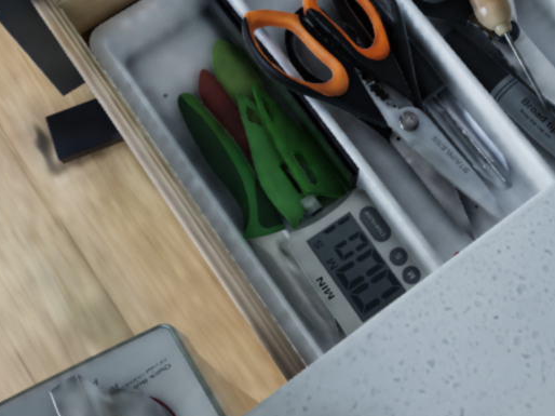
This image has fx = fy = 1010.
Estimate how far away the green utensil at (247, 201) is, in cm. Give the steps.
Real size ≈ 18.5 cm
Endpoints: (188, 92), (320, 334)
Apparent size = √((320 − 188)² + (334 − 92)²) = 276 px
Depth = focal length × real size ÷ apparent size = 1010 × 18.5 ÷ 276 = 67.7 cm
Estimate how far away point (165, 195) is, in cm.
58.9
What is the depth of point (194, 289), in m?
1.398
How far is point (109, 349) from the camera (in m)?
0.495
